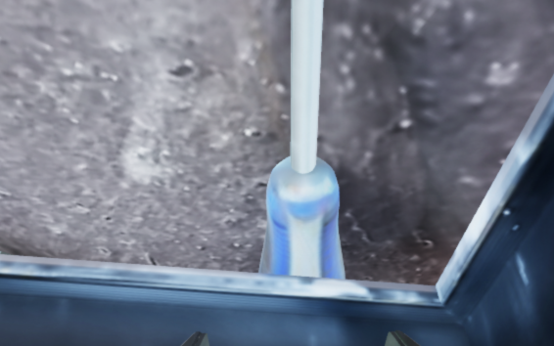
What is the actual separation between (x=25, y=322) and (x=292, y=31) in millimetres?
113

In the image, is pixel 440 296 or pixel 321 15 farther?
pixel 440 296

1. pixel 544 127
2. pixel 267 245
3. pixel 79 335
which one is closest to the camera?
pixel 544 127

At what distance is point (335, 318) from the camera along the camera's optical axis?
0.493ft

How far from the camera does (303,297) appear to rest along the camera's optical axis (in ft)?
0.47

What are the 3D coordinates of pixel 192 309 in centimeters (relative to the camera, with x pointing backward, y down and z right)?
(-14.8, 4.3, -2.6)

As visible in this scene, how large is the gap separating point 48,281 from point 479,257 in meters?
0.12

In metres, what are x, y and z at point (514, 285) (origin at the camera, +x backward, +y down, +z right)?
(-0.127, 0.031, 0.065)

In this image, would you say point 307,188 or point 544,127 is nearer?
point 544,127

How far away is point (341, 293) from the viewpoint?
0.14 meters

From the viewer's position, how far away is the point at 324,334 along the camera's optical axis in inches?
5.74

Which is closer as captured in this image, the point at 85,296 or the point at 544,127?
the point at 544,127

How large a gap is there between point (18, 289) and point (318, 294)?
0.09 m

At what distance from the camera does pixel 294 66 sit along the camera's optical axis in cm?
11.7

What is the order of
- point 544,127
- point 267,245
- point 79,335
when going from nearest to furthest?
1. point 544,127
2. point 79,335
3. point 267,245

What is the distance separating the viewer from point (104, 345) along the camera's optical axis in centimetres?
13.6

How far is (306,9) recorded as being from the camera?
0.10 m

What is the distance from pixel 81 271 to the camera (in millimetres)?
139

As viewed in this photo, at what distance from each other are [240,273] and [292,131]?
47 mm

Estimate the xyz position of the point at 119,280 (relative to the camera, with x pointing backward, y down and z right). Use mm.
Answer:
(-139, 32, -46)

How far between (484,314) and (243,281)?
0.241 feet

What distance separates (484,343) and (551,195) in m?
0.05

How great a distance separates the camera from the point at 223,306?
0.484ft
